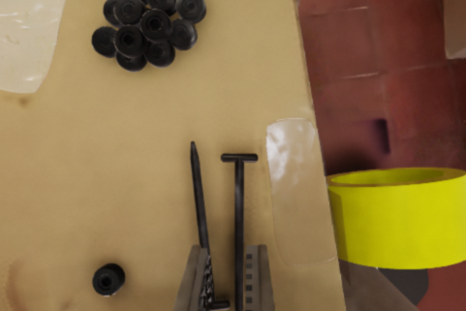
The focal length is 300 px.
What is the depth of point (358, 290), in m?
0.78
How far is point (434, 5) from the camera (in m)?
1.09
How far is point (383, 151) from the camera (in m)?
1.08
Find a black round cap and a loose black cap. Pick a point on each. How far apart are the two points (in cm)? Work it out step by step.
Black round cap: at (189, 33), depth ≈ 15.5 cm
Loose black cap: at (108, 277), depth ≈ 15.9 cm
Gap in the image plane ≈ 13.5 cm
Depth gap = 15.9 - 15.5 = 0.4 cm
Distance = sqrt(gap in the image plane^2 + depth gap^2) = sqrt(13.5^2 + 0.4^2) = 13.5 cm
